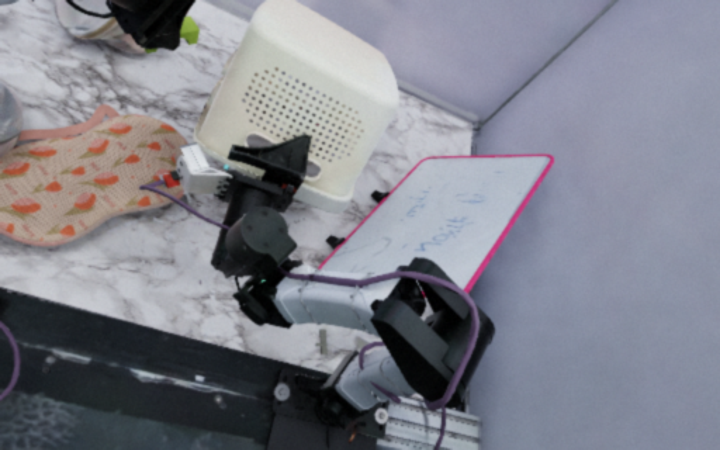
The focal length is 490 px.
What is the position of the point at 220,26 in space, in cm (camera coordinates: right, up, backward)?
(-30.2, 43.0, -106.8)

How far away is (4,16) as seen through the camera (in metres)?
0.875

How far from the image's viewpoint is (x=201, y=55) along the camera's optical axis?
101.6cm

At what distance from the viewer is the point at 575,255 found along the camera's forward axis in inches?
34.14

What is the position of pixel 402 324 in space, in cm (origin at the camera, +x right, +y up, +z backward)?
(4.0, -9.3, -46.4)

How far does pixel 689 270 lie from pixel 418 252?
38.2 centimetres

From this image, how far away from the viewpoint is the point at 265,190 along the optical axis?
0.653 m

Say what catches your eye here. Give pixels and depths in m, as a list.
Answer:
- cream laundry basket (273, 31): 0.650 m

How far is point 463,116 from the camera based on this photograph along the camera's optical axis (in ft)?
4.314

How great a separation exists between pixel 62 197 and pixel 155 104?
0.858 ft

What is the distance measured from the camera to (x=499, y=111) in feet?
4.170

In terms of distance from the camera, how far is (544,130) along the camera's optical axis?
1.067 metres

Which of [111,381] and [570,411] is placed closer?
[111,381]

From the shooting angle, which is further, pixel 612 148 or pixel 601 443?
pixel 612 148

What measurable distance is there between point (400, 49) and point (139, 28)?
0.698 meters

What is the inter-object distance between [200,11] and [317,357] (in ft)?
2.511

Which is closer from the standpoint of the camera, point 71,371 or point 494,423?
point 71,371

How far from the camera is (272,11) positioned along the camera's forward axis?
0.735 meters
